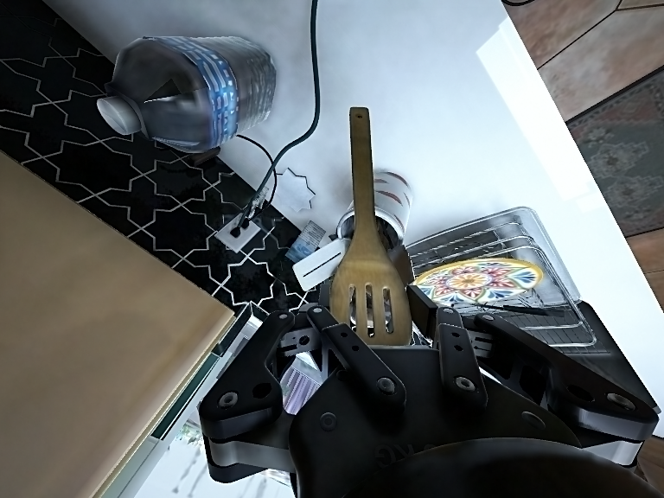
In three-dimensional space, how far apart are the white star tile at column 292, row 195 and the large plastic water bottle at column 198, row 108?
approx. 34 centimetres
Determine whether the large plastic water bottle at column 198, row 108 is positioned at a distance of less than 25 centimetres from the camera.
no
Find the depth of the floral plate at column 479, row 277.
approx. 49 centimetres
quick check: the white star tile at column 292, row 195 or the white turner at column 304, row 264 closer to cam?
the white turner
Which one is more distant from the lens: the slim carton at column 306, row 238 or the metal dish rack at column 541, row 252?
the slim carton
